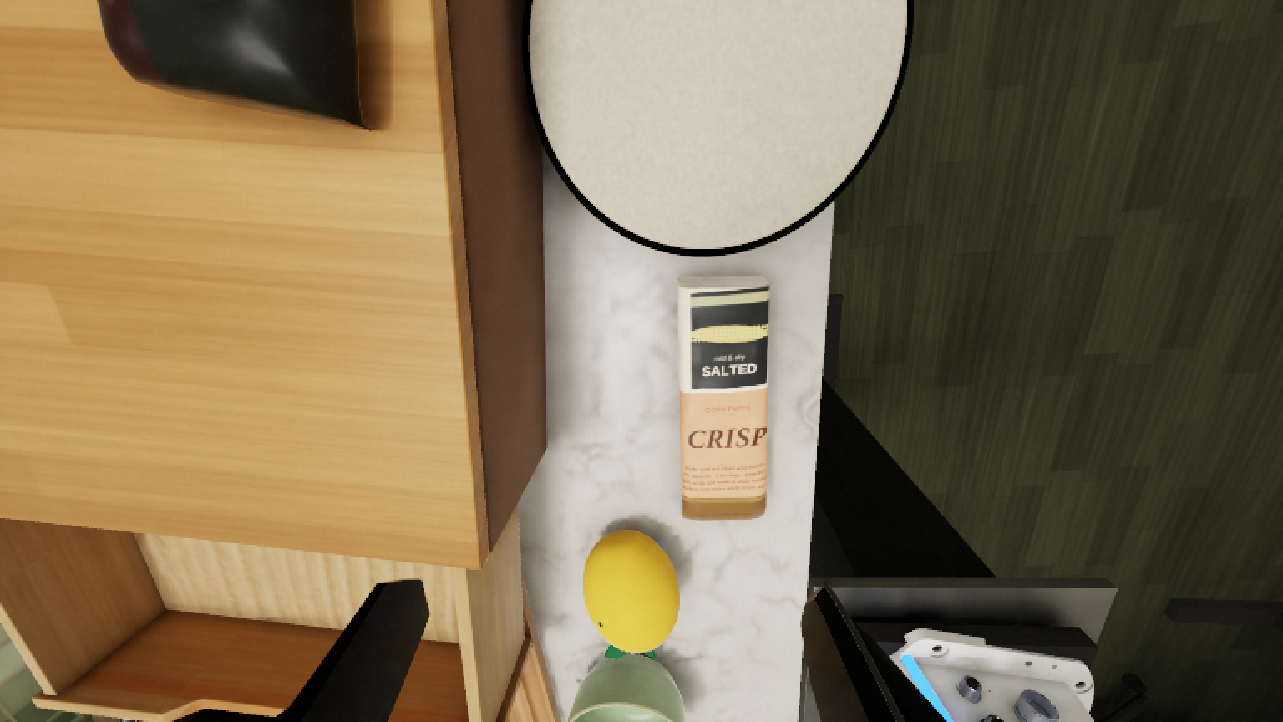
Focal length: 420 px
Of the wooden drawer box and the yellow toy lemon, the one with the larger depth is the yellow toy lemon.
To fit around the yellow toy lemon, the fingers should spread 8 cm.
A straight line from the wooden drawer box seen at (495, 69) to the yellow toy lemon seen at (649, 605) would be 36 cm long.
